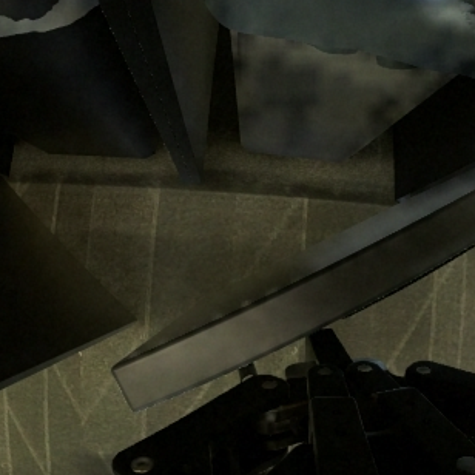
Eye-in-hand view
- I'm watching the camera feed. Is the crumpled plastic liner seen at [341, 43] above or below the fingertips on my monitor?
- Above.
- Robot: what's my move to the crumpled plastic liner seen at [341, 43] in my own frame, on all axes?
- Right: 5.8 cm, then up: 19.3 cm, then forward: 19.4 cm.
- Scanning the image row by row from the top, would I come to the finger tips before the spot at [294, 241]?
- No.
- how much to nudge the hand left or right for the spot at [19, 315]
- Left: 27.4 cm.
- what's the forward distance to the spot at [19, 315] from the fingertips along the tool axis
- 22.3 cm.
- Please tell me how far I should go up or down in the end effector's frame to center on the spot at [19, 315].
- Down: 7.0 cm.
